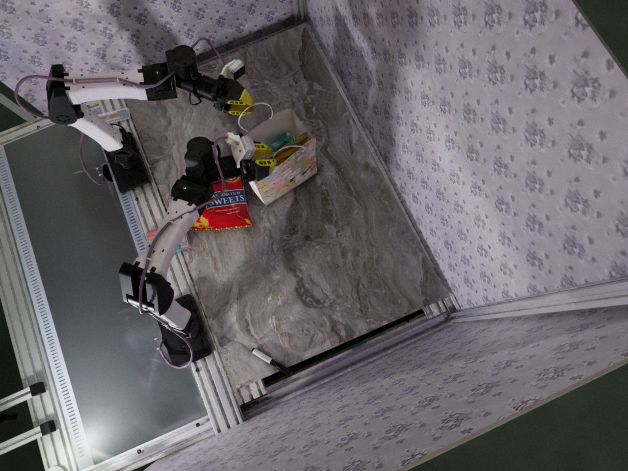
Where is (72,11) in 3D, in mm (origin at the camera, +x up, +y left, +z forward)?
(640, 689, 1216)

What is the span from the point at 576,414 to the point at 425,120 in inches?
67.85

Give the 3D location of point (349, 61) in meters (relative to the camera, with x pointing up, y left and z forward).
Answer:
(0.548, -0.112, 1.342)

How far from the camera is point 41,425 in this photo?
126.1 centimetres

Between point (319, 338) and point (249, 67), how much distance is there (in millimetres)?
981

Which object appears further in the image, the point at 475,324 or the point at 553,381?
the point at 475,324

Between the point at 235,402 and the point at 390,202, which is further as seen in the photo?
the point at 390,202

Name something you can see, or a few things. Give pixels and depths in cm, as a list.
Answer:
- paper bag (282,120): 123.6 cm

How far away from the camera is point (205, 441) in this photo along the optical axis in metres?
1.21

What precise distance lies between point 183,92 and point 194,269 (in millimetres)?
645

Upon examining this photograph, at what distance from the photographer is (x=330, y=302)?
133.4 cm

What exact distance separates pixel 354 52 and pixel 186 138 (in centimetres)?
64.1

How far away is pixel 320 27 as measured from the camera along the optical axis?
149.7cm

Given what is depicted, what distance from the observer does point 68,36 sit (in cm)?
128.1

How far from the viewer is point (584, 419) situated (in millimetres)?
1936

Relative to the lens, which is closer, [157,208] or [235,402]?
[235,402]

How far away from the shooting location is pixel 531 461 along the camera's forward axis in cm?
190.7

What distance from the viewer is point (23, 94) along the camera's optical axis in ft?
4.62
